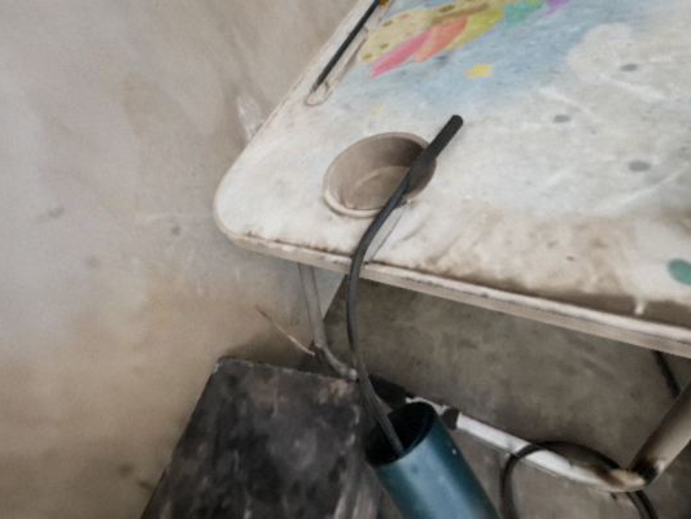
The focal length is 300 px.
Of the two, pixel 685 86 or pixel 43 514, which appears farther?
pixel 43 514

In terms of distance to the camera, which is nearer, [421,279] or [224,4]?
[421,279]

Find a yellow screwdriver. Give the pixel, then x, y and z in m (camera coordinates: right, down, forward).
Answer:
(337, 55), at (-0.007, -0.207, 0.307)

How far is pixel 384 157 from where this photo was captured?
9.23 inches

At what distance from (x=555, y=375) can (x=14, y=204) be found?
1.483 feet

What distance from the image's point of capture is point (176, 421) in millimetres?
285

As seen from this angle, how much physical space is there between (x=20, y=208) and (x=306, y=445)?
231 millimetres

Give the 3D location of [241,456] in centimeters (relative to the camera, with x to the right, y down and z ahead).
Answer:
(-7.9, 15.1, 23.4)

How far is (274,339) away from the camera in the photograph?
378mm

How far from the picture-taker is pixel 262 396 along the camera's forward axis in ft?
0.832

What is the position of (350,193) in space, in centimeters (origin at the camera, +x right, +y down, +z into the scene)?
(0.5, -5.2, 24.1)

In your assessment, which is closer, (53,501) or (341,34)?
(53,501)

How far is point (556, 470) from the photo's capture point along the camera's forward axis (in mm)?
263

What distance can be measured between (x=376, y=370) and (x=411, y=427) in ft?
0.522

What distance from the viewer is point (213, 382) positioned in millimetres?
277

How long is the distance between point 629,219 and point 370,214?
0.401 ft

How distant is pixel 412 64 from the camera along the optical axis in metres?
0.262

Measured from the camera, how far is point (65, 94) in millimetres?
179

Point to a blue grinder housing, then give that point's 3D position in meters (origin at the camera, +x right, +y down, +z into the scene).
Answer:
(421, 482), at (0.043, 0.123, 0.167)
